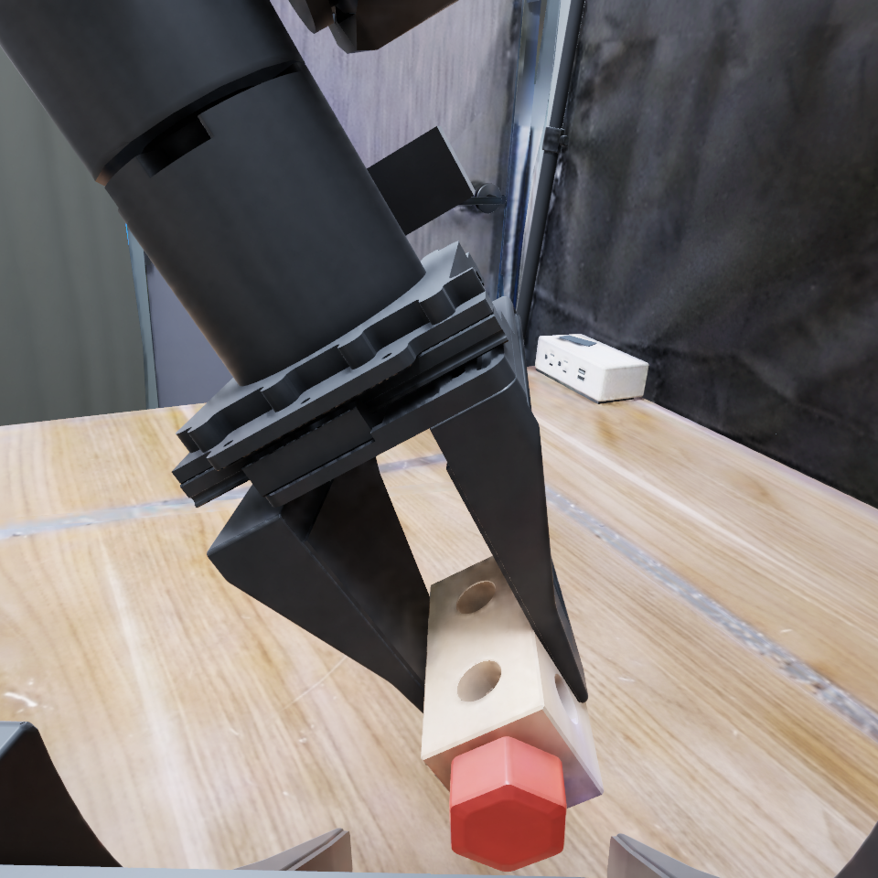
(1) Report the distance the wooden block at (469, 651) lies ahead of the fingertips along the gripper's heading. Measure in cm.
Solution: 4.1 centimetres.
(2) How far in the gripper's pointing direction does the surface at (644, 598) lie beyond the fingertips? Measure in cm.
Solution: That'd be 35.4 centimetres.
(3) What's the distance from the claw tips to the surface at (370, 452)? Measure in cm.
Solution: I'd put it at 8.1 centimetres.
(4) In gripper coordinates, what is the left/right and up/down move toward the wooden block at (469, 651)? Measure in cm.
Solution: It's 0.3 centimetres left and 1.5 centimetres up in the gripper's frame.
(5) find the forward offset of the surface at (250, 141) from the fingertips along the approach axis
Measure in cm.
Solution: 6.4 centimetres forward.
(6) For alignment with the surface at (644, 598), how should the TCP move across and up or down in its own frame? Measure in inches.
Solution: The alignment correction needed for the surface at (644, 598) in the gripper's own frame is 4.4 inches right and 7.0 inches down.
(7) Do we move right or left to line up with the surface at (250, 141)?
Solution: Left.
